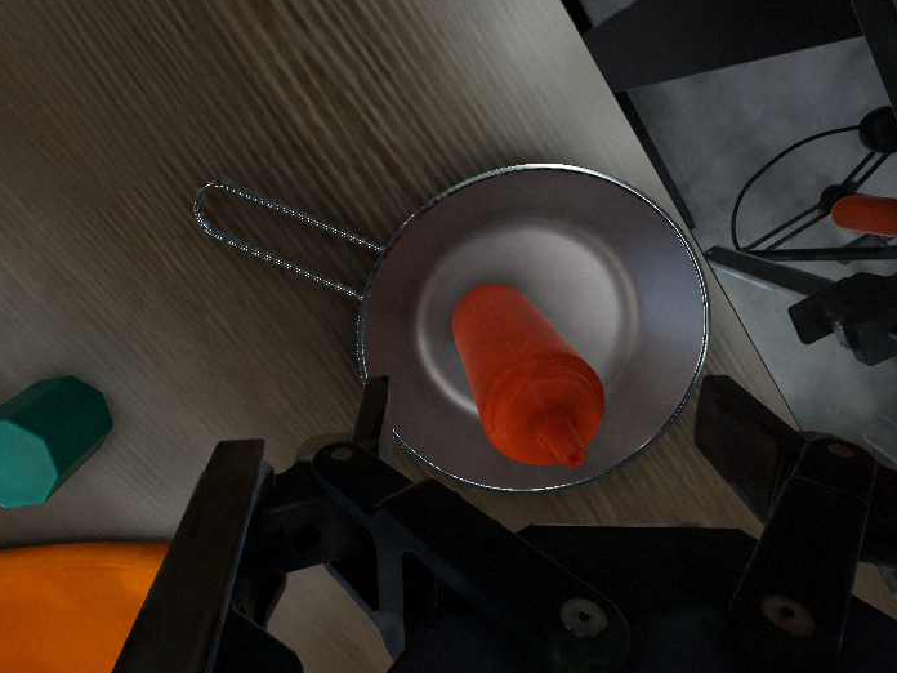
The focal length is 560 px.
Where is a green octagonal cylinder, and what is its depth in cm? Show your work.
Location: (59, 441)
Edge pixels: (9, 399), (64, 483)
Apparent size = sqrt((64 - 9)^2 + (483 - 399)^2) = 100 px
Physical size ≈ 4.0 cm
Depth = focal length * physical size / apparent size = 560 * 4.0 / 100 = 22.4 cm
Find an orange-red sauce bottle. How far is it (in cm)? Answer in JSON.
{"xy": [523, 423], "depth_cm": 14.9}
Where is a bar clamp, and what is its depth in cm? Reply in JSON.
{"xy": [844, 307], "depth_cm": 25.9}
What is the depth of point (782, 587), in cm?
7.5
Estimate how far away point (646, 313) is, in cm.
23.4
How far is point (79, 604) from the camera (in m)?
0.266
